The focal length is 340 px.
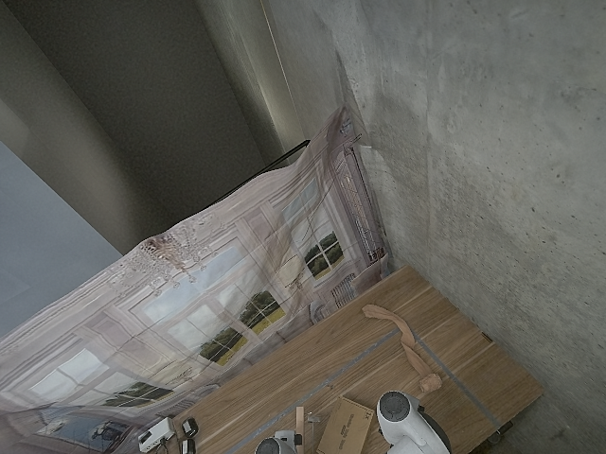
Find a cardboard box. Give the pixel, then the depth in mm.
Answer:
[340, 432], 1229 mm

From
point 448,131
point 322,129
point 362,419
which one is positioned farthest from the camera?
point 362,419

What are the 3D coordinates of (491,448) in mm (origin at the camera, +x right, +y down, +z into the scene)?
(1011, 1188, 1802)

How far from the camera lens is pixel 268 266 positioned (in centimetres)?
123.4

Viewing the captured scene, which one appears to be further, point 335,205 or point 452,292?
point 452,292

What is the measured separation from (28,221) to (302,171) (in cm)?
121.5

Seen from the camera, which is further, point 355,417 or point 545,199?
point 355,417

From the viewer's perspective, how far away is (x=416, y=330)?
57.97 inches

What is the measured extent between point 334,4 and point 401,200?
75.9cm

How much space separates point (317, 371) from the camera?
1.470m

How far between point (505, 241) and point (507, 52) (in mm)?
535

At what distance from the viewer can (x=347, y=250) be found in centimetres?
150.3

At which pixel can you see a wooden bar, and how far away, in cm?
(299, 420), 124.2 cm

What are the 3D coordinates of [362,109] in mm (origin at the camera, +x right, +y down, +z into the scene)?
(220, -437, 1250)

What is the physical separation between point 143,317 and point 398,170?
3.404ft

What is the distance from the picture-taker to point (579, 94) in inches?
23.67

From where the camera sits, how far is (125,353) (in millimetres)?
1073

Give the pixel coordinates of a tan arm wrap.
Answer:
(429, 377)

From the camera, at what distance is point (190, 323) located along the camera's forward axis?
1.141 m

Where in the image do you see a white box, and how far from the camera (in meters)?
[158, 437], 1.422 meters

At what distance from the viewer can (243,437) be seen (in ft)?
4.498
